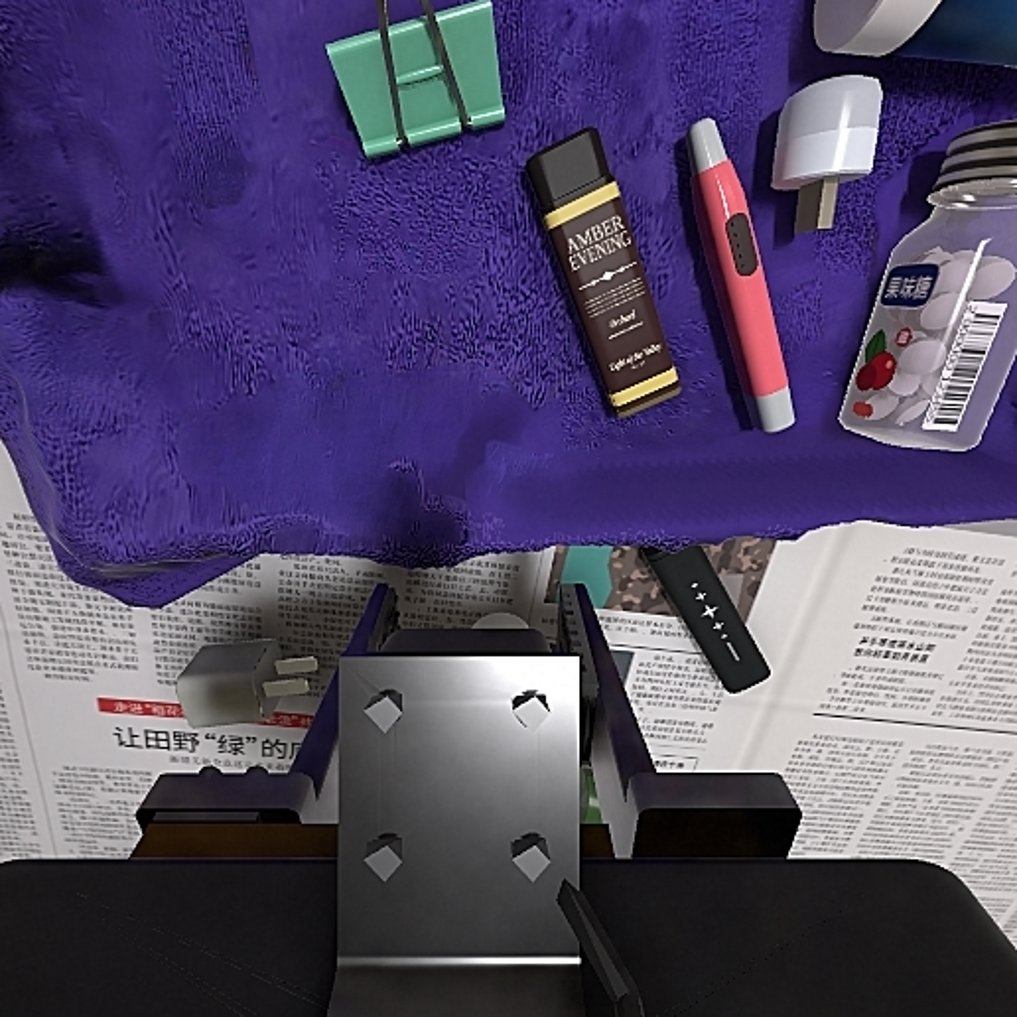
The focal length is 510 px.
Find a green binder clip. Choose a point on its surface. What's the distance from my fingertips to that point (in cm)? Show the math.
Where the fingertips would meet: pixel (480, 619), depth ≈ 15.1 cm
Green binder clip: pixel (436, 77), depth ≈ 13.2 cm
Ahead = object depth − fingertip depth = 13.2 − 15.1 = -1.9 cm
Right of the fingertips ≈ -1.1 cm
Down from the fingertips ≈ -14.5 cm
Distance = √(ahead² + right² + down²) = √((-1.9)² + (-1.1)² + (-14.5)²) = 14.7 cm
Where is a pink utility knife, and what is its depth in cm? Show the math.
Position in the image: (722, 198)
Edge pixels: (699, 122), (776, 431)
Size in pixels = √((776 − 699)² + (431 − 122)²) = 318 px
Actual size ≈ 9.3 cm
Depth = focal length × actual size ÷ size in pixels = 510 × 9.3 ÷ 318 = 14.9 cm
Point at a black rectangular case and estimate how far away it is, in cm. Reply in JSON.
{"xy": [698, 588], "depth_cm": 20.1}
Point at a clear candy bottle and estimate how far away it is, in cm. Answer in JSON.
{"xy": [968, 338], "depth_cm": 14.3}
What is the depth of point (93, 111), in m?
0.139
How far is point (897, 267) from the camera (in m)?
0.156
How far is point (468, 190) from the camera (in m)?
0.153
